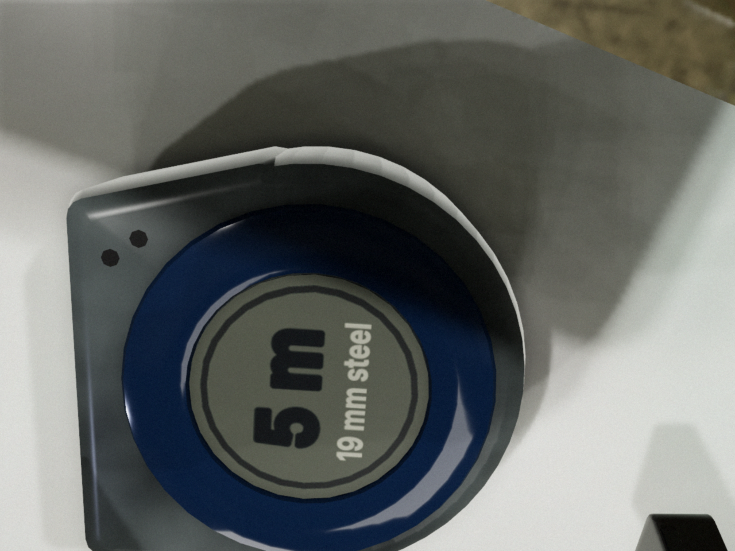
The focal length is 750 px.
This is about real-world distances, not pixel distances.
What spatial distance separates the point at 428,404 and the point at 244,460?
0.094ft

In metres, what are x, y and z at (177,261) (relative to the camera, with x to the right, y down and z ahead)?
(-0.027, -0.002, 0.105)

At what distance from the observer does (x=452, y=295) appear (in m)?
0.106

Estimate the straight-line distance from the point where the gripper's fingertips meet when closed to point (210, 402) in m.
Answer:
0.017

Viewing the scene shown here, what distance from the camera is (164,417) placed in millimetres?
109

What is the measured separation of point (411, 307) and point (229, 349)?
2.7cm

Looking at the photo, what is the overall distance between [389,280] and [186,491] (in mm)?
45

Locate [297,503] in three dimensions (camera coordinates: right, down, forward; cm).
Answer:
(-1.1, 3.4, 11.3)

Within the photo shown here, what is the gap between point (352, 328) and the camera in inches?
4.24

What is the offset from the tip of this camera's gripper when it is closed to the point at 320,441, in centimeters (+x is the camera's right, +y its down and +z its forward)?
(0.3, -0.3, 0.8)

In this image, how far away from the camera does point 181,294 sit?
0.105m

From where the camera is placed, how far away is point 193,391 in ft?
0.360

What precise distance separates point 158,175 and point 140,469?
0.145 ft

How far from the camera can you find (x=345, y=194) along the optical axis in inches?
4.08

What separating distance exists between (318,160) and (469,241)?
0.080 feet

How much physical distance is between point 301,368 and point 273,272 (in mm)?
15

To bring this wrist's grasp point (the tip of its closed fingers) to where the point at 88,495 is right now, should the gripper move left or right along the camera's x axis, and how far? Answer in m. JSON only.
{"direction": "left", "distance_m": 0.033}

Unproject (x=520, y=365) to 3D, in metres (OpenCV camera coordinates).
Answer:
(0.023, 0.013, 0.111)

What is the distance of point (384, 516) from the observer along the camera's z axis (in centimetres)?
11.3

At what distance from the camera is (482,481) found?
11.5 centimetres

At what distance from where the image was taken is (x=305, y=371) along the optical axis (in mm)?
109
